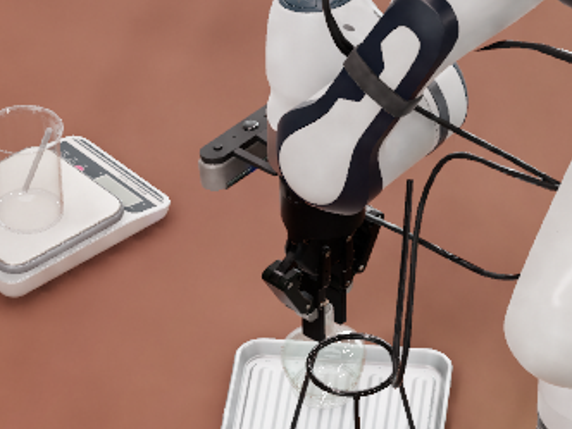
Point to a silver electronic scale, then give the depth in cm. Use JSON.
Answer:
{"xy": [118, 198], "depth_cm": 404.1}

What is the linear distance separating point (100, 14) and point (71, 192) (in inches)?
13.27

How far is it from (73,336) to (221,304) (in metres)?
0.142

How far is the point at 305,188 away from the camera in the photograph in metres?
3.523

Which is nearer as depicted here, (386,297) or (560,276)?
(560,276)

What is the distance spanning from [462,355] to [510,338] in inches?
20.76

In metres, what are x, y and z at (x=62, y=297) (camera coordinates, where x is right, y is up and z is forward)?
(-0.206, -0.076, 3.988)

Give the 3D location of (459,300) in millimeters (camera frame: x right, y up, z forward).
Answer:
(159, -79, 3976)

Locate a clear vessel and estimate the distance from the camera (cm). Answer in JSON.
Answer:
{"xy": [19, 198], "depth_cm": 397.1}

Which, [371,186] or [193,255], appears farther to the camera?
[193,255]

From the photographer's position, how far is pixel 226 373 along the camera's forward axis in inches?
153.60

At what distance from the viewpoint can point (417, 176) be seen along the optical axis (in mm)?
4121

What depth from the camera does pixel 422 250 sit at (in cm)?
403.4

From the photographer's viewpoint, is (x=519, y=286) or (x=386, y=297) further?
(x=386, y=297)

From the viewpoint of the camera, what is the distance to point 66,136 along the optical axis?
417.7 cm

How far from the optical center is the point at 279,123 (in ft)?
11.608

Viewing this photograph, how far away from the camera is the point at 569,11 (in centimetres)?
432.6

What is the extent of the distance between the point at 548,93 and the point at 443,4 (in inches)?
33.27

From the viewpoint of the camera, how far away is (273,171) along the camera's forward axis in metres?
3.699
